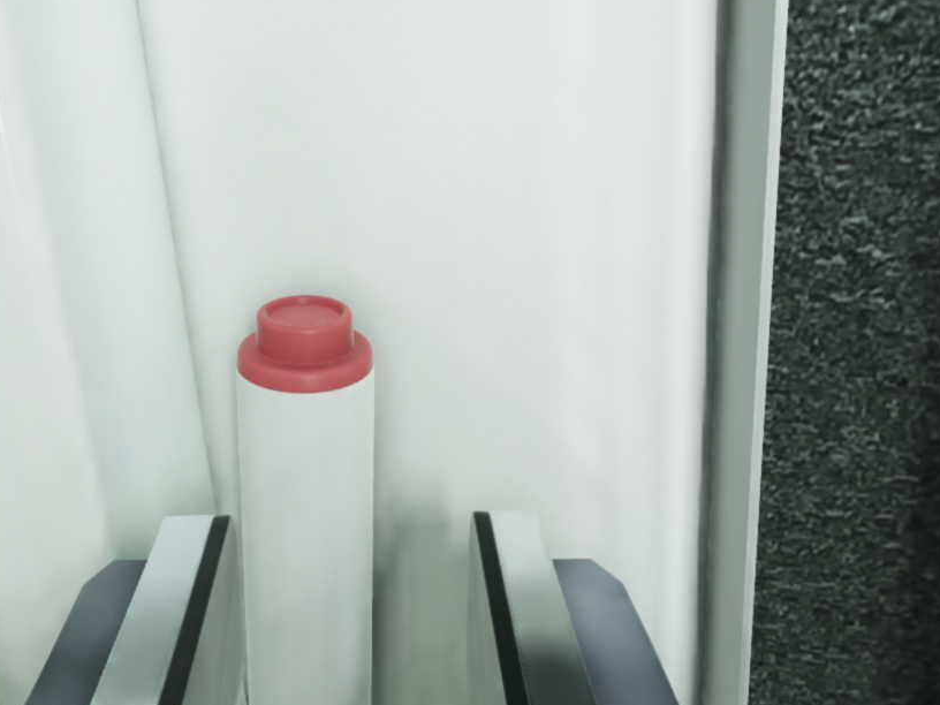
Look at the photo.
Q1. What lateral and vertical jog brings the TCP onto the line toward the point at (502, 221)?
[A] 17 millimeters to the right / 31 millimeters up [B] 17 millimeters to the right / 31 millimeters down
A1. A

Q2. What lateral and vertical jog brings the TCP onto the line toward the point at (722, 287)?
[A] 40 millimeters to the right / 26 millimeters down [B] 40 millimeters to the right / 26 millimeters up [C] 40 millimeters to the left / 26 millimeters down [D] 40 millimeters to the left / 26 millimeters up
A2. B

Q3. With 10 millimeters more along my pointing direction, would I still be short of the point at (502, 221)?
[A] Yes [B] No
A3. A

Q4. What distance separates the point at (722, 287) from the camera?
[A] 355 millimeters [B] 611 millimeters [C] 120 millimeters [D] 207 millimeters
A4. C

